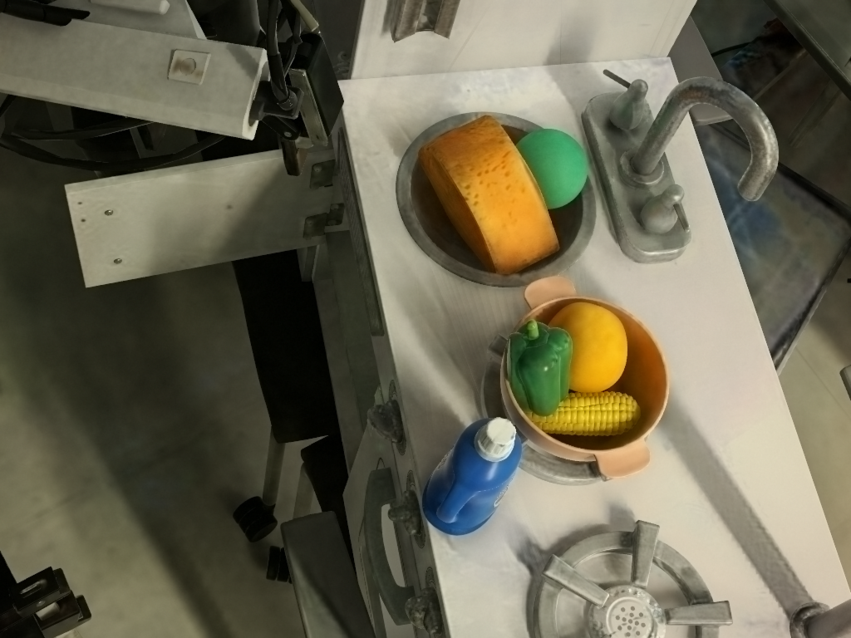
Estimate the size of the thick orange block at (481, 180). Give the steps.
Actual span ≈ 12.5 cm
Opposite edges: (455, 129), (527, 266)
Apparent span = √((527 − 455)² + (266 − 129)²) = 155 px
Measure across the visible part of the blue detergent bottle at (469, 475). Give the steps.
Actual span ≈ 5.0 cm
Opposite edges: (443, 458), (503, 498)
Apparent span = √((503 − 443)² + (498 − 458)²) = 72 px
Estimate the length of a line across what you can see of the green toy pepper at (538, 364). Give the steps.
Actual span ≈ 6.2 cm
Opposite edges: (534, 412), (542, 323)
Apparent span = √((542 − 534)² + (412 − 323)²) = 89 px
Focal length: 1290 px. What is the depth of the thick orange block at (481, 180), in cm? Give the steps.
Depth = focal length × actual span / apparent span = 1290 × 12.5 / 155 = 104.0 cm
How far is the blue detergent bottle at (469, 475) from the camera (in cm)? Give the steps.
Depth = focal length × actual span / apparent span = 1290 × 5.0 / 72 = 89.6 cm
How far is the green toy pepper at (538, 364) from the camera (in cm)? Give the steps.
Depth = focal length × actual span / apparent span = 1290 × 6.2 / 89 = 89.9 cm
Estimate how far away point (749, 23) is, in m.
2.314
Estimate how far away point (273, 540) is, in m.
1.795
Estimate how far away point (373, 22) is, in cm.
101.3
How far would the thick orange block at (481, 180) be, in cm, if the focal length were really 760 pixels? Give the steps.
Depth = focal length × actual span / apparent span = 760 × 12.5 / 155 = 61.3 cm
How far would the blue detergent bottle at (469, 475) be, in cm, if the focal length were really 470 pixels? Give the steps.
Depth = focal length × actual span / apparent span = 470 × 5.0 / 72 = 32.6 cm
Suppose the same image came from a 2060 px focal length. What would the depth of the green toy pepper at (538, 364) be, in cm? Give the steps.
Depth = focal length × actual span / apparent span = 2060 × 6.2 / 89 = 143.5 cm
